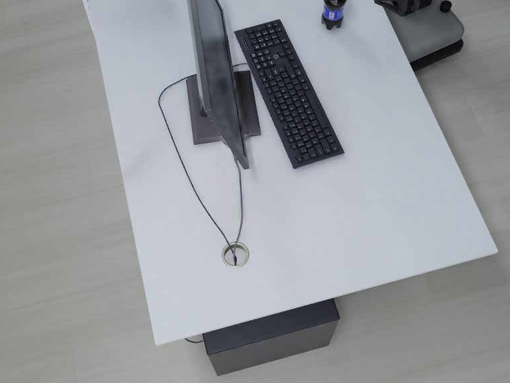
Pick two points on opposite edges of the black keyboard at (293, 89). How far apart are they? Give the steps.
Physical size ≈ 13.6 cm
Opposite edges: (264, 103), (311, 82)
Size in the image = √((311 - 264)² + (103 - 82)²) = 51 px
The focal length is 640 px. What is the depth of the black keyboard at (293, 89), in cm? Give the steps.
Distance = focal length · physical size / size in the image = 640 · 13.6 / 51 = 170.7 cm
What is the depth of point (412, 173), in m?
1.55
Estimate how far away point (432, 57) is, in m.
2.48
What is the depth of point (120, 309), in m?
2.20
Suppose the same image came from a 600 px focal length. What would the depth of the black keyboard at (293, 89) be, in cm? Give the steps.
Distance = focal length · physical size / size in the image = 600 · 13.6 / 51 = 160.0 cm
